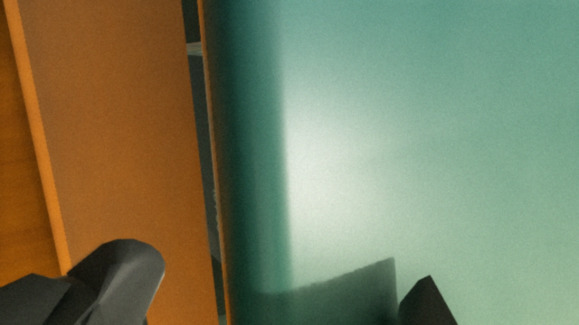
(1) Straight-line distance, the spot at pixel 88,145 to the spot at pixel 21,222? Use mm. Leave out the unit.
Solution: 170
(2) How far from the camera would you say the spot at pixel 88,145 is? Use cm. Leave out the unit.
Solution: 19.5
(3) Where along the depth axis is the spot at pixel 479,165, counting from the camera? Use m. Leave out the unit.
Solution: 0.100
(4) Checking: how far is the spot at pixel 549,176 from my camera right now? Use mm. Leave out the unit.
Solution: 117
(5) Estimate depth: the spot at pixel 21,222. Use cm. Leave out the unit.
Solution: 32.8
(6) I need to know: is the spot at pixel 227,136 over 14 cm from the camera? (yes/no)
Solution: No
